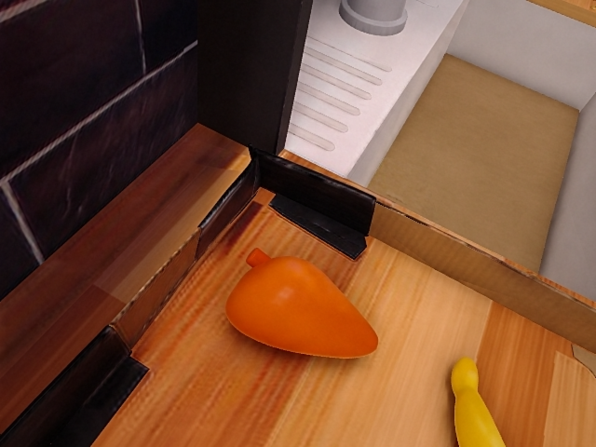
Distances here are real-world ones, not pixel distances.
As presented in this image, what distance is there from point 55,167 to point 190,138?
0.273 feet

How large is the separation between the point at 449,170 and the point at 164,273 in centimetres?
30.4

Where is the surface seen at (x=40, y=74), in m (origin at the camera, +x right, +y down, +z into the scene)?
(-0.077, -0.045, 0.141)

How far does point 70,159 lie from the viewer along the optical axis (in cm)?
17.0

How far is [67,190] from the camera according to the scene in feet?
0.581

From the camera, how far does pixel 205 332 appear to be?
178mm

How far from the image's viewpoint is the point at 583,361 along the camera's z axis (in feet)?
0.646

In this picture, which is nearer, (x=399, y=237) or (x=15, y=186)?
(x=15, y=186)

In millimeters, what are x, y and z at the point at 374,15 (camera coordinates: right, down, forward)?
(53, -143, 324)

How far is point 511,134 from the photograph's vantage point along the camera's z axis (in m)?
0.440

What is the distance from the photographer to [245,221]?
213 mm

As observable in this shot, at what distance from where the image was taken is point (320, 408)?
168 mm

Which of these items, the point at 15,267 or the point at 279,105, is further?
the point at 279,105

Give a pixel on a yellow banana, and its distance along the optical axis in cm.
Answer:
(473, 431), 15.6 cm

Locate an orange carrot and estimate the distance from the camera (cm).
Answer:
[276,311], 15.5 cm

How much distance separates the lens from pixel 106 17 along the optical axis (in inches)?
6.06

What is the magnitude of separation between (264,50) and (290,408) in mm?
141

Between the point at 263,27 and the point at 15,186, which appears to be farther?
the point at 263,27

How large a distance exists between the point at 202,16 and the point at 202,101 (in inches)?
1.76
